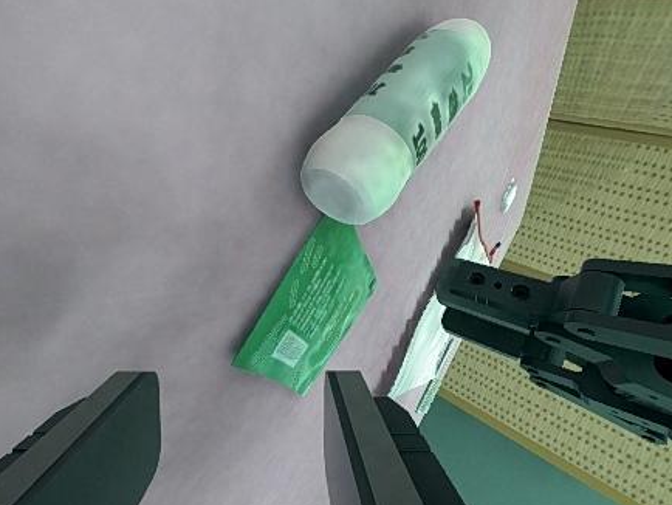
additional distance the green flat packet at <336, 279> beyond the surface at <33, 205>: 12.3 cm
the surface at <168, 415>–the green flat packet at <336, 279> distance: 10.0 cm
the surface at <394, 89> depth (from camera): 13.1 cm
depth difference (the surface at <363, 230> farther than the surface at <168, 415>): 7.8 cm
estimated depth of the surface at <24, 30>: 5.3 cm
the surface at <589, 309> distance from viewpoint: 12.1 cm
